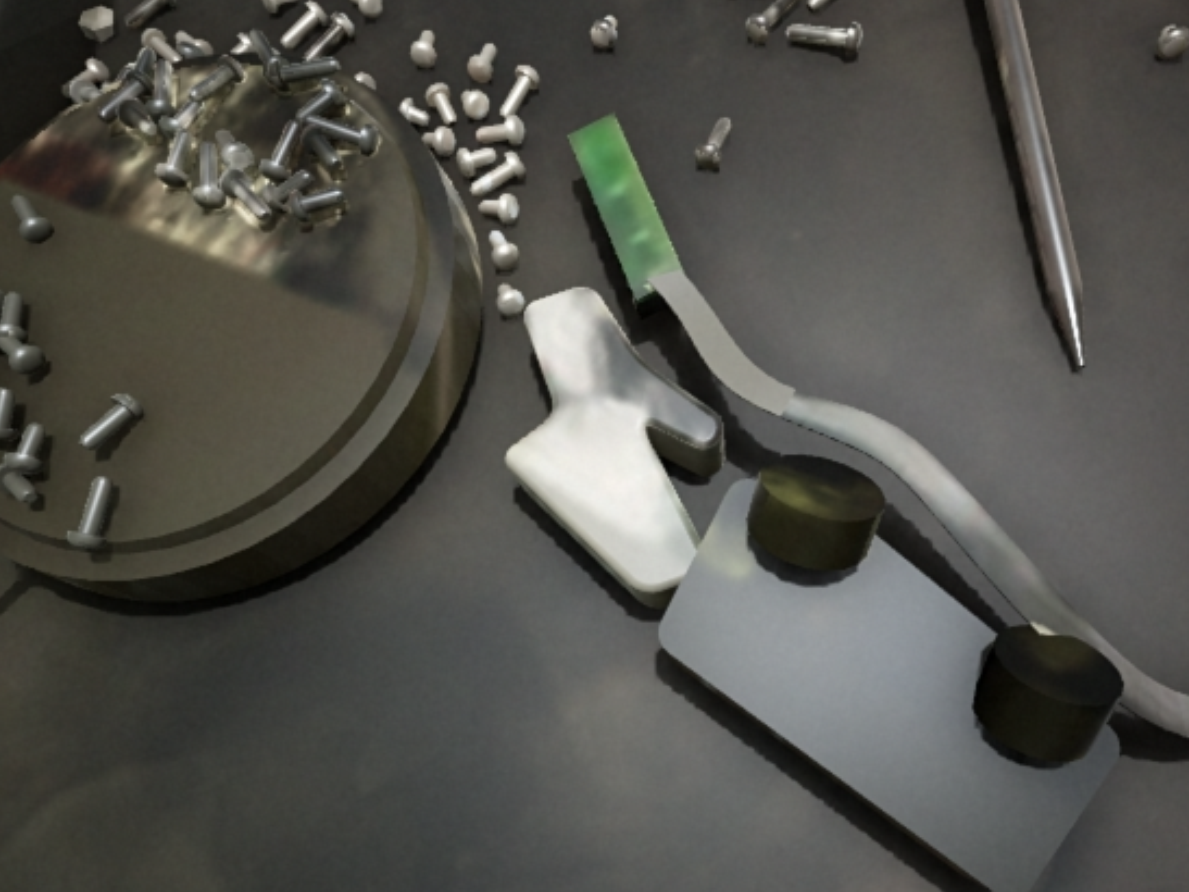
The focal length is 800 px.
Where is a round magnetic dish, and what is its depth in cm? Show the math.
Location: (109, 368)
Opposite edges: (108, 595), (283, 54)
Size in pixels = √((283 − 108)² + (595 − 54)²) = 569 px
Real size ≈ 9.9 cm
Distance from the camera = focal length × real size ÷ size in pixels = 800 × 9.9 ÷ 569 = 13.9 cm
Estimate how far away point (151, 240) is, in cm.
14.2
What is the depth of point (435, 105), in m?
0.163
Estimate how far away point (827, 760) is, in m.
0.107
